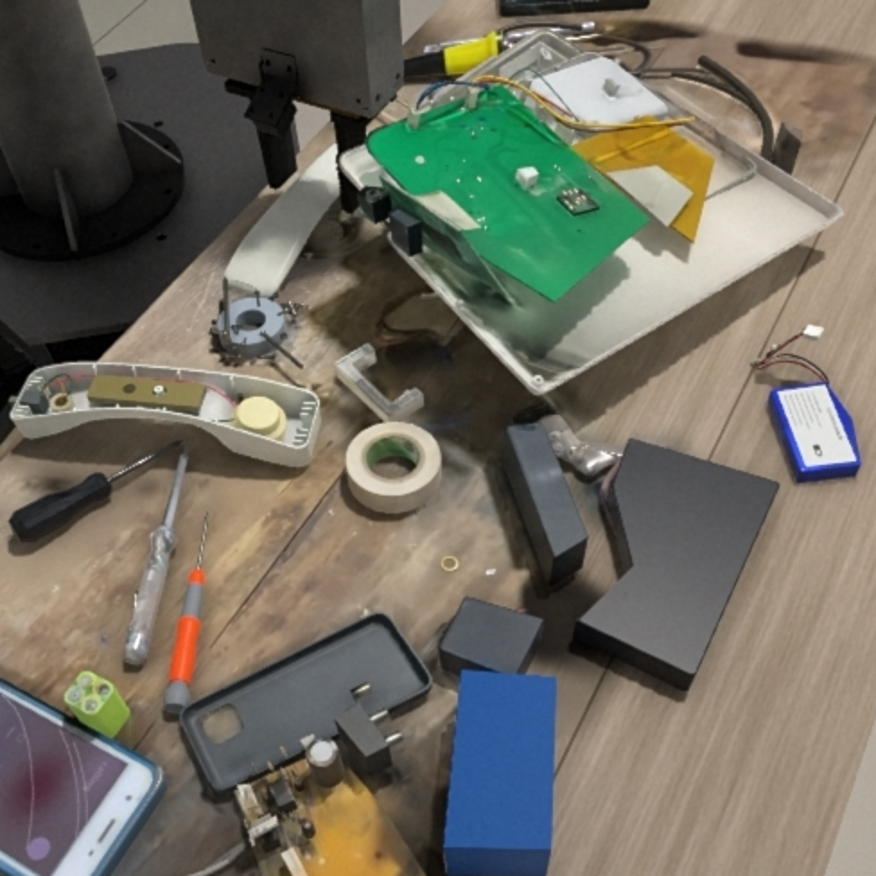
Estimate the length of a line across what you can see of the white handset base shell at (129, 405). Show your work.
Real span ≈ 20.9 cm
Opposite edges: (19, 393), (319, 426)
Span in pixels = √((319 - 19)² + (426 - 393)²) = 302 px
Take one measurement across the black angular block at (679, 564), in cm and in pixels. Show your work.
Real span ≈ 7.4 cm
Opposite edges: (615, 535), (733, 588)
Span in pixels = √((733 - 615)² + (588 - 535)²) = 129 px
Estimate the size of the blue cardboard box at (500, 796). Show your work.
Real span ≈ 10.1 cm
Opposite edges: (495, 875), (510, 673)
Span in pixels = √((510 - 495)² + (875 - 673)²) = 203 px
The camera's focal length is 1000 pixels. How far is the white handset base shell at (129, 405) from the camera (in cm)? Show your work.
Distance = focal length · real span / span in pixels = 1000 · 20.9 / 302 = 69.2 cm
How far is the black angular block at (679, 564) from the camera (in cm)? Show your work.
Distance = focal length · real span / span in pixels = 1000 · 7.4 / 129 = 57.4 cm
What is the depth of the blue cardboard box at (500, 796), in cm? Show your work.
Distance = focal length · real span / span in pixels = 1000 · 10.1 / 203 = 49.8 cm
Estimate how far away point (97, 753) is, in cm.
54.8
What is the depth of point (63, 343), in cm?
126.4
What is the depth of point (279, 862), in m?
0.510
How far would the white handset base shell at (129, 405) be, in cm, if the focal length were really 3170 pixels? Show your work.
Distance = focal length · real span / span in pixels = 3170 · 20.9 / 302 = 219.4 cm
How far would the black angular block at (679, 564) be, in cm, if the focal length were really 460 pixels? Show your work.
Distance = focal length · real span / span in pixels = 460 · 7.4 / 129 = 26.4 cm
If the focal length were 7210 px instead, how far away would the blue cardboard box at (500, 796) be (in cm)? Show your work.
Distance = focal length · real span / span in pixels = 7210 · 10.1 / 203 = 358.7 cm
